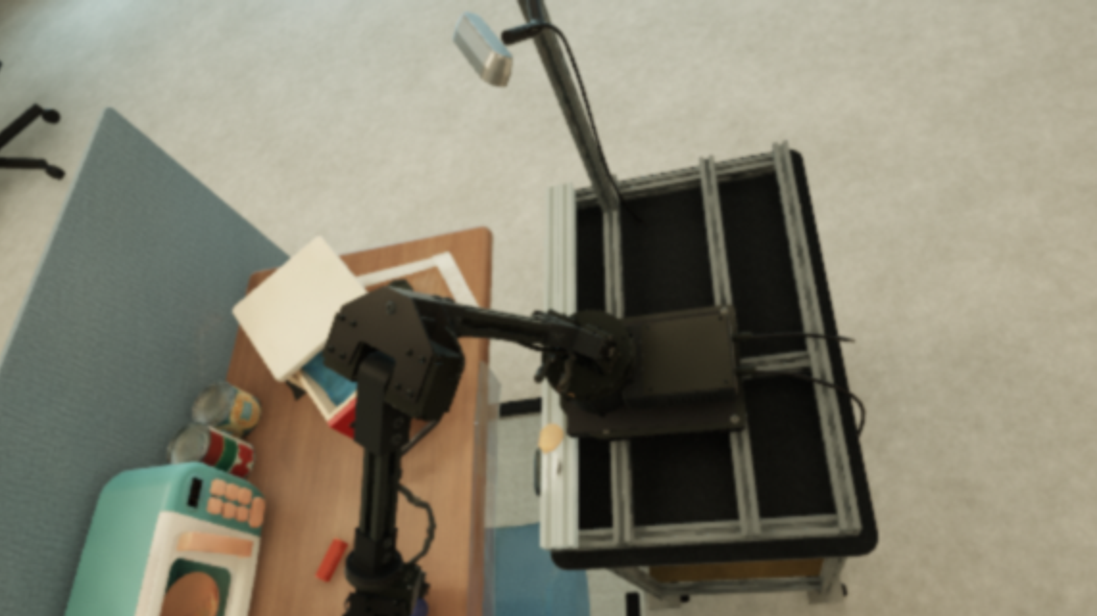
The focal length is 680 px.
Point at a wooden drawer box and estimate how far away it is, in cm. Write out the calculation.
Position in the image: (300, 315)
Endpoints: (261, 357), (355, 277)
Span in the image = √((355 - 261)² + (357 - 277)²) = 123 px
Actual span ≈ 15.0 cm
Depth = focal length · actual span / span in the image = 680 · 15.0 / 123 = 82.9 cm
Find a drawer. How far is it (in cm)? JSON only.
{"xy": [346, 425], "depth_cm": 80.3}
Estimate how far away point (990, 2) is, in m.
1.704
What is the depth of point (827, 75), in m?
1.749
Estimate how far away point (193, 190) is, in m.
0.975
